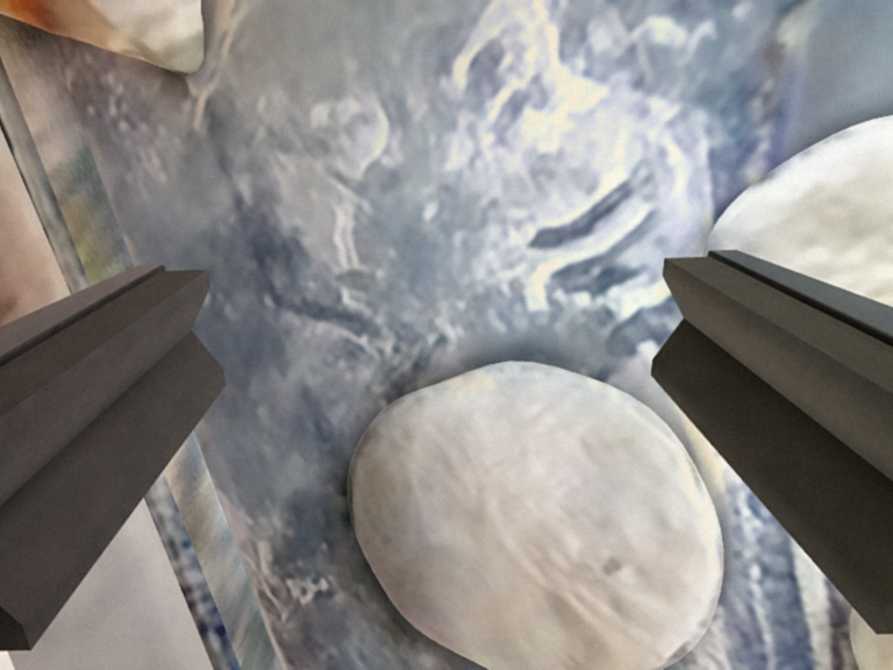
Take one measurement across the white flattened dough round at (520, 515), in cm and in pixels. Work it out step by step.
Actual span ≈ 14.6 cm
Endpoints: (350, 515), (715, 515)
Span in the image = 715 - 350 = 365 px
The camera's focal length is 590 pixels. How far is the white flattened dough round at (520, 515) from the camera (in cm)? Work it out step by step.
Distance = focal length · actual span / span in the image = 590 · 14.6 / 365 = 23.6 cm
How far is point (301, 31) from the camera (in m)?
0.24
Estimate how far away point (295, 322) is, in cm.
26.1
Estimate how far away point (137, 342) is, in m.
0.07
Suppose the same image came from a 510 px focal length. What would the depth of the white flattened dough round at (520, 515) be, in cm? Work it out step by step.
Distance = focal length · actual span / span in the image = 510 · 14.6 / 365 = 20.4 cm
